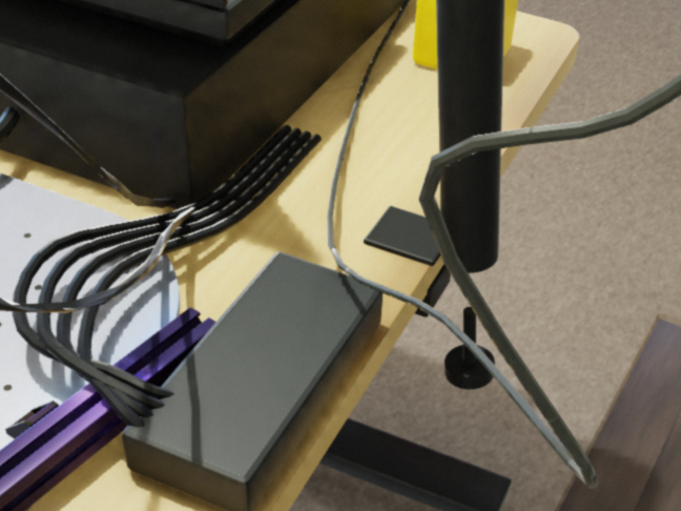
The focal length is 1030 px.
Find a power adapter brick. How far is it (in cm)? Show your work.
Position in the image: (258, 408)
Endpoints: (198, 342), (314, 420)
Size in pixels = √((314 - 198)² + (420 - 342)²) = 140 px
Actual size ≈ 8.3 cm
Depth = focal length × actual size / size in pixels = 1030 × 8.3 / 140 = 61.1 cm
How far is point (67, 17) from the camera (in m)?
0.755
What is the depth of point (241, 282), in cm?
70.6
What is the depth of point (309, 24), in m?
0.833
